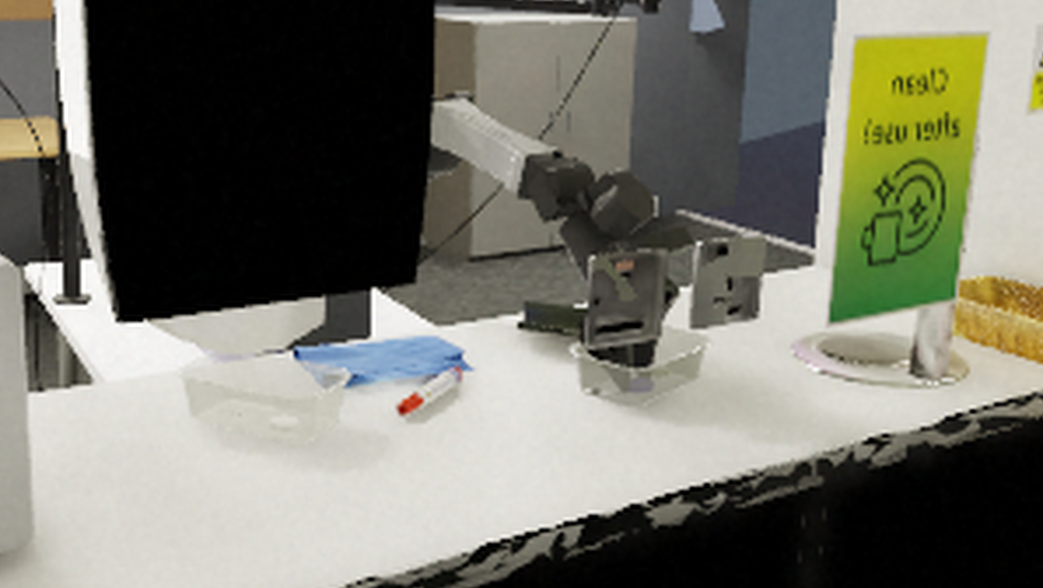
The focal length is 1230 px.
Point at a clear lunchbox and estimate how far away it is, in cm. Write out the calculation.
Location: (306, 407)
Edges: (182, 380), (338, 409)
Size in the image = √((338 − 182)² + (409 − 380)²) = 159 px
Real size ≈ 17.1 cm
Depth = focal length × real size / size in the image = 1230 × 17.1 / 159 = 132.3 cm
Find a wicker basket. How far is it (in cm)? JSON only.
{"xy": [992, 302], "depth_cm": 177.9}
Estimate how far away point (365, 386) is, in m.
1.46
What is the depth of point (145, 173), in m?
0.84
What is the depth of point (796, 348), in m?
1.63
